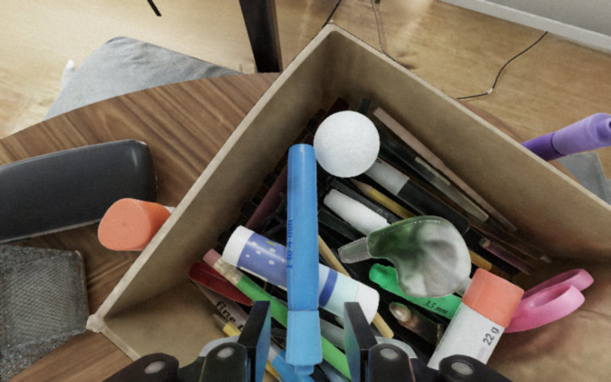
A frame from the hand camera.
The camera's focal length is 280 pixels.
How far does the camera sit from the blue glue stick at (251, 245)? Approx. 6.3 inches
How far does the camera sit from the scissors at (542, 303)? Approx. 6.7 inches
How far does the camera sit from the mesh bin at (26, 322)? Approx. 9.0 inches
How far does the camera sit from the spot at (367, 302)? Approx. 6.1 inches
How far does the camera sit from the white golf ball at (338, 142)? Approx. 6.3 inches
How far does the camera sit from the spot at (248, 176)? Approx. 7.8 inches
How far ahead, along the approach direction, is the spot at (208, 262) from the gripper fingers? Approx. 1.6 inches
Which direction, left or right, aligns the end effector with the scissors at (542, 303)? Right
